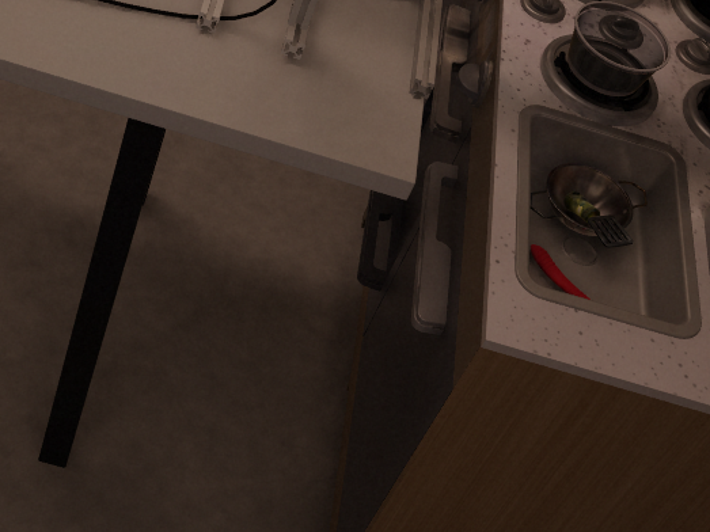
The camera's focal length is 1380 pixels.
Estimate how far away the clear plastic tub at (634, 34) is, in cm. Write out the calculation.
Physical span: about 9.3 cm
Edges: (574, 29), (655, 70)
Apparent span = sqrt((655 - 574)^2 + (70 - 29)^2) = 91 px
Depth = focal length * physical span / apparent span = 1380 * 9.3 / 91 = 141.0 cm
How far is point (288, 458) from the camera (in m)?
1.805
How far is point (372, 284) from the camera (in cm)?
179.5
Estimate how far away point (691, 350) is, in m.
1.274
